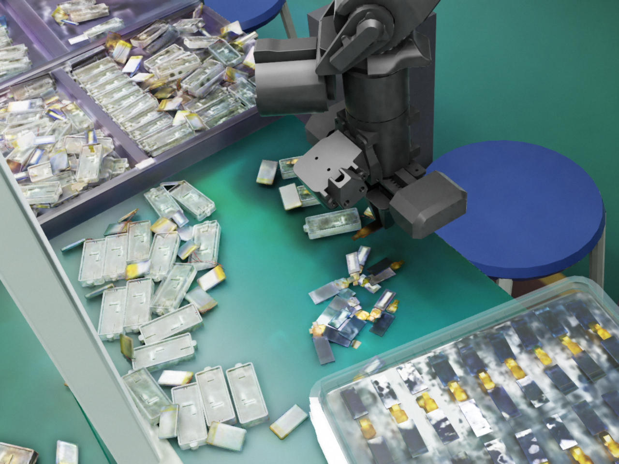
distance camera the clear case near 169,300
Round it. about 74cm
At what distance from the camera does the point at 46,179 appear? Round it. about 88cm
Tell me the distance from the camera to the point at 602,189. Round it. about 172cm
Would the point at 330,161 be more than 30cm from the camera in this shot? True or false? true
